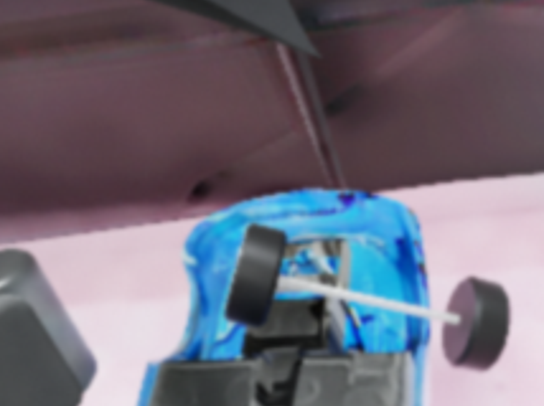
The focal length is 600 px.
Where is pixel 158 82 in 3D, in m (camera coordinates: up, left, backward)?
(0.027, 0.024, -0.144)

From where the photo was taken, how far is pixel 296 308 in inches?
5.01

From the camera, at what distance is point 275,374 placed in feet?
0.40

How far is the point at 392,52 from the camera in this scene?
0.13m

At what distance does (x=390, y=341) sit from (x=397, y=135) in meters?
0.05

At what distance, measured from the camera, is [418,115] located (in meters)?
0.14

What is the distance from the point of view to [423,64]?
131mm

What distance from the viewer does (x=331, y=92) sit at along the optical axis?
140 millimetres

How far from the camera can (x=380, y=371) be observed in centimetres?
11.0

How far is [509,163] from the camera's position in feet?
0.51

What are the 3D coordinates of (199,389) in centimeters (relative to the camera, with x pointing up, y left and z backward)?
(-3.6, 1.3, -12.0)

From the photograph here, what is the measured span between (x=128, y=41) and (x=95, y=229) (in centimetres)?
7.5

